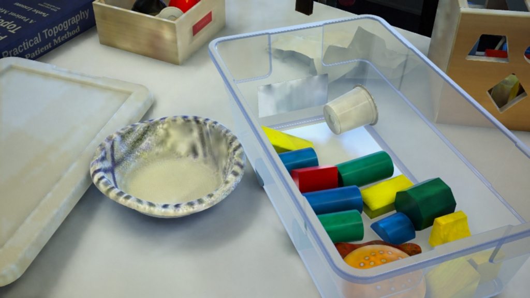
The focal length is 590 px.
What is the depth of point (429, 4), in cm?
181.3
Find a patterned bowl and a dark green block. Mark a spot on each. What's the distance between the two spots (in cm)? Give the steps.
Patterned bowl: pixel (197, 155), depth: about 63.6 cm
Dark green block: pixel (422, 210), depth: about 53.3 cm
Difference in the image plane: about 21.8 cm
Depth difference = 63.6 - 53.3 = 10.3 cm
Distance = sqrt(difference in the image plane^2 + depth difference^2) = sqrt(21.8^2 + 10.3^2) = 24.1 cm
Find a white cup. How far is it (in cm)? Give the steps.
Position in the image: (347, 118)
Opposite edges: (327, 123), (374, 100)
Size in pixels = sqrt((374 - 327)^2 + (123 - 100)^2) = 52 px
Physical size: about 6.0 cm
Distance from the camera = focal length * physical size / size in pixels = 590 * 6.0 / 52 = 68.1 cm
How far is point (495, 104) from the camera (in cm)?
67.2
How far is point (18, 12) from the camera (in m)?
0.812
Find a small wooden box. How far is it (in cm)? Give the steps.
Position in the image: (205, 14)
Opposite edges: (97, 32), (216, 32)
Size in pixels = 216 - 97 = 119 px
Physical size: about 16.5 cm
Distance from the camera = focal length * physical size / size in pixels = 590 * 16.5 / 119 = 81.8 cm
